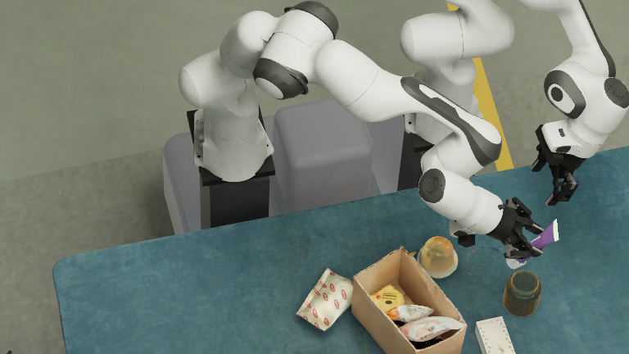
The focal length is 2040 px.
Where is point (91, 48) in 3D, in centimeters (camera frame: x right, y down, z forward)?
(-63.8, -36.6, 584.2)

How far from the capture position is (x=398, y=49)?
587.7 cm

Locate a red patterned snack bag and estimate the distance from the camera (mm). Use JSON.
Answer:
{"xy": [325, 294], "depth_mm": 4495}

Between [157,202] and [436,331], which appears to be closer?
[436,331]

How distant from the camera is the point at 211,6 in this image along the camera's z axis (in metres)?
5.943

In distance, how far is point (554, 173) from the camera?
173.43 inches

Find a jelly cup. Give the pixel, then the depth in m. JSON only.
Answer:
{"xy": [435, 261], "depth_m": 4.523}

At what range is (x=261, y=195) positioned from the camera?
475.1 cm

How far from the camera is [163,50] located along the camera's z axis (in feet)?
19.184

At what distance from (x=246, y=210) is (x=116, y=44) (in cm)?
122.8

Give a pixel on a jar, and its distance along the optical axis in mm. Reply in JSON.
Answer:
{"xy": [522, 304], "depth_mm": 4466}

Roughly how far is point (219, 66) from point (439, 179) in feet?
1.937

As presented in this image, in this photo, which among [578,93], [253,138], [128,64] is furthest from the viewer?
[128,64]

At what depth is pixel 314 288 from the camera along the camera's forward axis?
14.792 ft

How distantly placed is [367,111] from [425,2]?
193.9 cm

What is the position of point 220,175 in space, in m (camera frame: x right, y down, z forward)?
(-0.214, -0.003, 4.674)

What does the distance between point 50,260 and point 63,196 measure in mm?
205

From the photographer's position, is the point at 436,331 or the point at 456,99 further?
the point at 456,99

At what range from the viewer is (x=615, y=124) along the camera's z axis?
426.5cm

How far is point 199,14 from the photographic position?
5925mm
